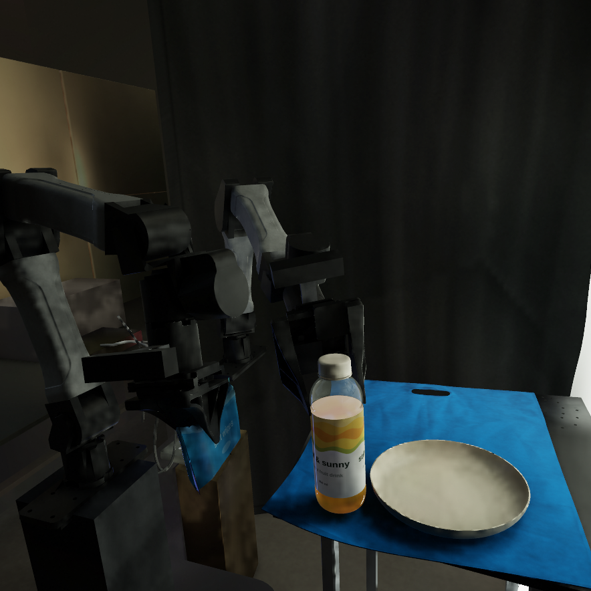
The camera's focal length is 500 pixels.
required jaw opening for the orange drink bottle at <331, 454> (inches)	2.5
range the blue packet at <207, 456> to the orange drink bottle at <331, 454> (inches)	5.8
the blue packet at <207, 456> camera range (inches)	22.9
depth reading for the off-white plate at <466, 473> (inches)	27.7
